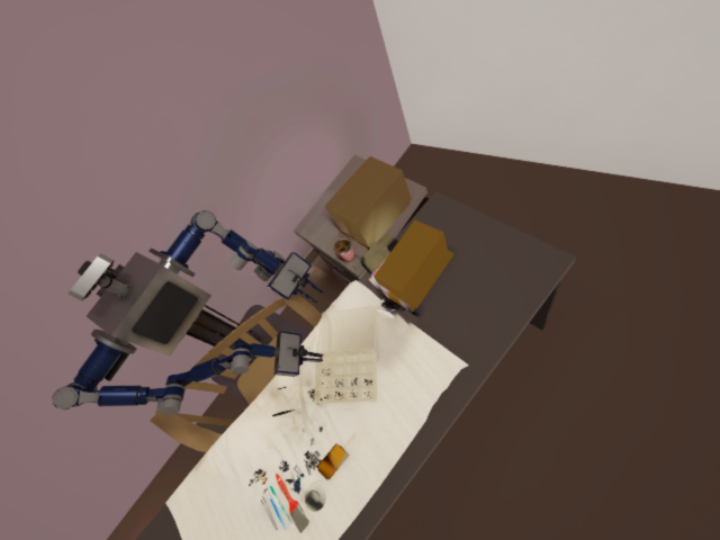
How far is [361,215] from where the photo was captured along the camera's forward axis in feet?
5.021

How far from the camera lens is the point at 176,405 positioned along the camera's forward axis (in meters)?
1.246

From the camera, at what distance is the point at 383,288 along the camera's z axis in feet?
4.720

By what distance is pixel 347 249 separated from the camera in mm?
1629

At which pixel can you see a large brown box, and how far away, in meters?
(374, 192), 1.565 meters

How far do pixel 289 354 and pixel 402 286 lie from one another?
487 mm

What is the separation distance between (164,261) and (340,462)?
38.54 inches

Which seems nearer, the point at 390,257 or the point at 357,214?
the point at 390,257

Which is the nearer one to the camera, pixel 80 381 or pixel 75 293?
pixel 75 293

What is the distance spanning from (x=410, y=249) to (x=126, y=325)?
103.0 centimetres

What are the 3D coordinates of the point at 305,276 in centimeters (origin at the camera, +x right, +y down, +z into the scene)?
(-20.2, 2.3, 135.5)

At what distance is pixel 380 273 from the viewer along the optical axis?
1.364 m

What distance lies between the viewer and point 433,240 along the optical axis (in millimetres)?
1358

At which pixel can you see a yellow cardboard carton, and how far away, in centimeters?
(421, 268), 134.6 centimeters

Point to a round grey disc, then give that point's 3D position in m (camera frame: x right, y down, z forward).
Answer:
[317, 498], at (-0.146, 0.790, 1.264)

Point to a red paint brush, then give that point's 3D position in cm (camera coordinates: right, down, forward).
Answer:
(298,520), at (-21.1, 86.2, 126.1)

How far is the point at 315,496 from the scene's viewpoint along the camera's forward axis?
1.268 m

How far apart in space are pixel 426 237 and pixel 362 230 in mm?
317

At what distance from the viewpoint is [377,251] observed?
1656 millimetres

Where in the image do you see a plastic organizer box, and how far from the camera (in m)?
(352, 350), 1.432 m

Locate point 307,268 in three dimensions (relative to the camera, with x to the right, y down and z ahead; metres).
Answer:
(-0.193, -0.006, 1.353)

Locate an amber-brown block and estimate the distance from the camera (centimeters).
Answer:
[333, 457], 130.4 centimeters

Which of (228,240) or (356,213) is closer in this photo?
(228,240)
